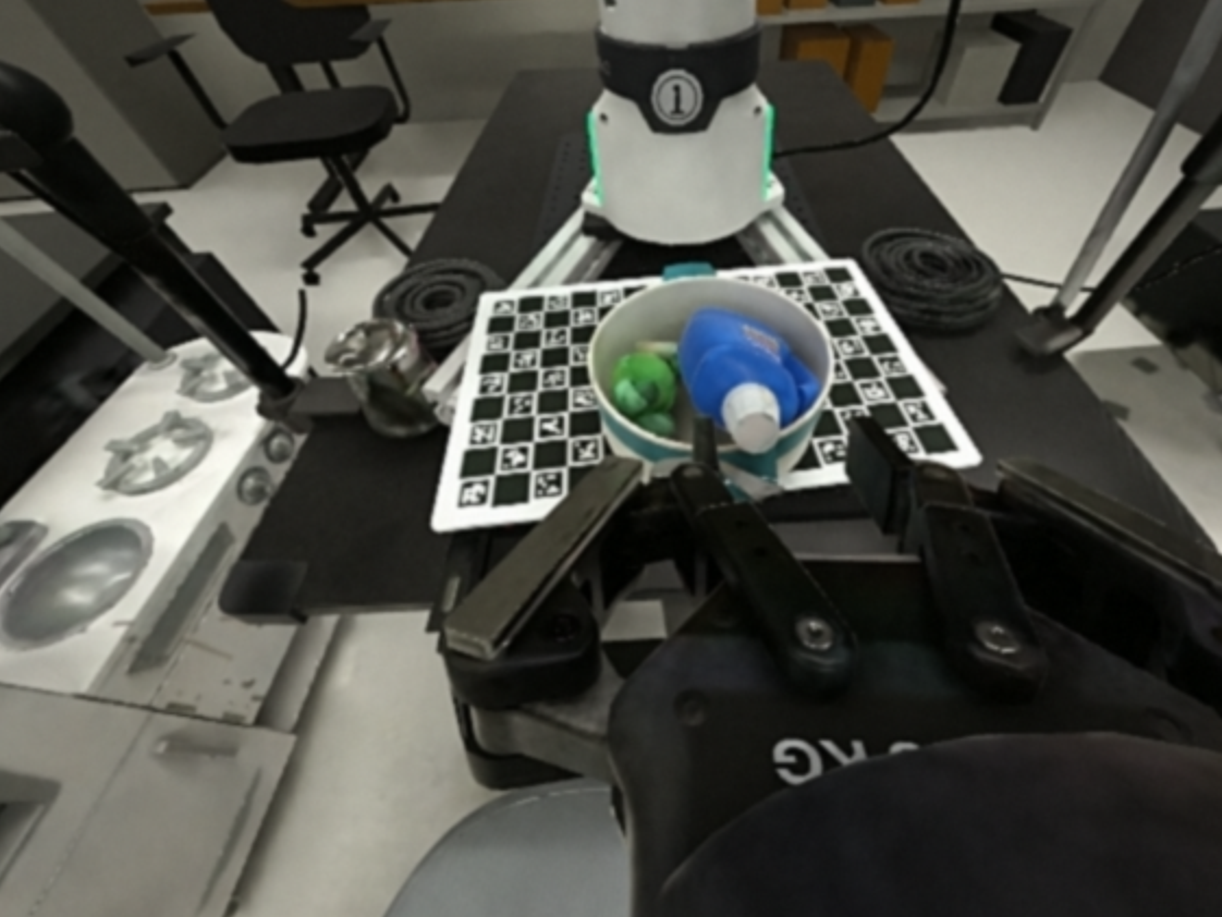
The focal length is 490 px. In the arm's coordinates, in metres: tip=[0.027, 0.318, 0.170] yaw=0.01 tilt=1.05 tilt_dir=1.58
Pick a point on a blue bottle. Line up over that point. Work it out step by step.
Blue bottle: at (737, 358)
Where the gripper would land: (742, 585)
Gap right in the picture ≈ -0.010 m
Gap up in the picture ≈ 0.054 m
Picture right, in the arm's axes = (cos(yaw), sin(yaw)) = (cos(0.01), sin(0.01)) = (1.000, 0.010)
Picture up, in the arm's axes = (-sin(yaw), cos(yaw)) = (-0.010, 1.000)
Move = gap right · picture right + gap up · picture up = -0.010 · (1.000, 0.010) + 0.054 · (-0.010, 1.000) = (-0.011, 0.054) m
Target = tip + move = (0.027, 0.318) + (-0.011, 0.054) = (0.016, 0.372) m
Length of the move = √((-0.011)² + 0.054²) = 0.055 m
Already lined up (within 0.02 m)? 0.055 ≥ 0.02, so no
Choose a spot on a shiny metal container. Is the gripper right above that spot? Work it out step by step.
Shiny metal container: at (386, 393)
Where the gripper would land: (742, 585)
Gap right in the picture ≈ -0.237 m
Gap up in the picture ≈ 0.107 m
Picture right, in the arm's axes = (cos(yaw), sin(yaw)) = (cos(0.01), sin(0.01)) = (1.000, 0.010)
Picture up, in the arm's axes = (-sin(yaw), cos(yaw)) = (-0.010, 1.000)
Move = gap right · picture right + gap up · picture up = -0.237 · (1.000, 0.010) + 0.107 · (-0.010, 1.000) = (-0.238, 0.105) m
Target = tip + move = (0.027, 0.318) + (-0.238, 0.105) = (-0.211, 0.423) m
Length of the move = √((-0.238)² + 0.105²) = 0.260 m
Lined up (within 0.02 m)? 0.260 ≥ 0.02, so no
